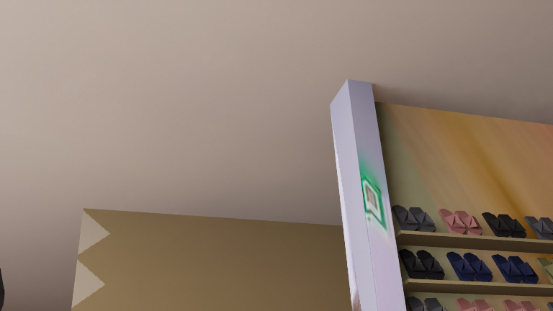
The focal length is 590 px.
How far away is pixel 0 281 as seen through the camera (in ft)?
0.299
